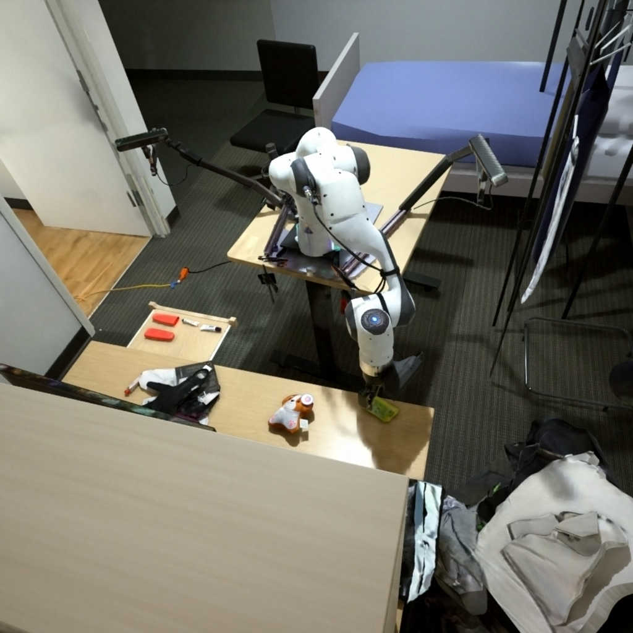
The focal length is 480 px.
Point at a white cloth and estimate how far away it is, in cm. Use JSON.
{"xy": [564, 561], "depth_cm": 142.1}
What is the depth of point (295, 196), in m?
1.61
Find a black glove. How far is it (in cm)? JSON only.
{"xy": [177, 392], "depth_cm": 149.3}
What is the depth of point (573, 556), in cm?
142.4
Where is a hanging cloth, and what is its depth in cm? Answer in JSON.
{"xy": [539, 264], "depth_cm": 160.2}
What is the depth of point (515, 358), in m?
2.42
